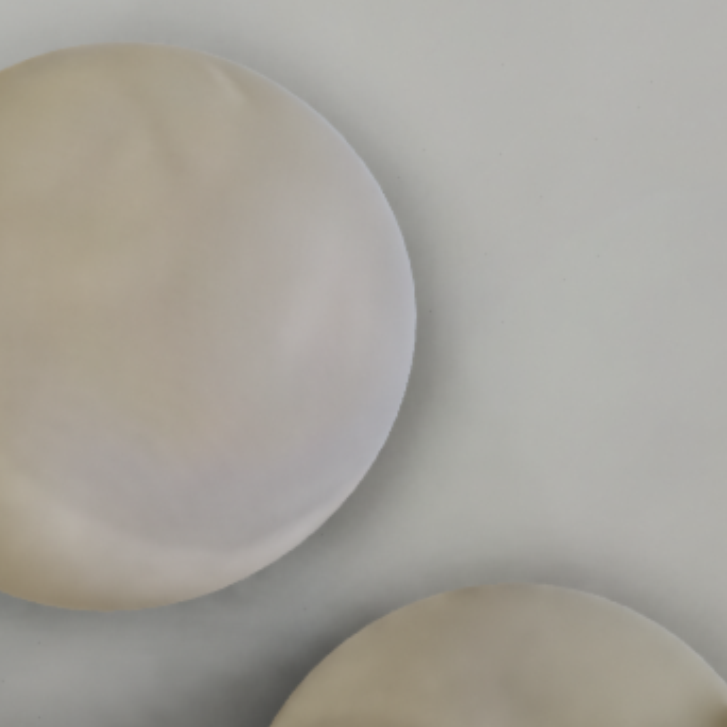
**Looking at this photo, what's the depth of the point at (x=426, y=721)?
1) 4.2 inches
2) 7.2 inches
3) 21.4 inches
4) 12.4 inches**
1

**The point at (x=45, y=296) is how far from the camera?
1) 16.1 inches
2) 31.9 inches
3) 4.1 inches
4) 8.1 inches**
3

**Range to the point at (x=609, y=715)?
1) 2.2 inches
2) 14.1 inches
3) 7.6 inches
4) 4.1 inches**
4

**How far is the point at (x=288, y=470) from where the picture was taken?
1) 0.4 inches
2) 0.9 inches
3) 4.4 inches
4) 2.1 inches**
3

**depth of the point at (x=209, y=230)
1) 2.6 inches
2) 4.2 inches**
2

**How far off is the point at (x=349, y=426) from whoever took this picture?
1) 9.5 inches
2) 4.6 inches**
2

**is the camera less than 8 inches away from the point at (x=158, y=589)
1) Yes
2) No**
1

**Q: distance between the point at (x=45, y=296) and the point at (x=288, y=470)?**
1.0 inches

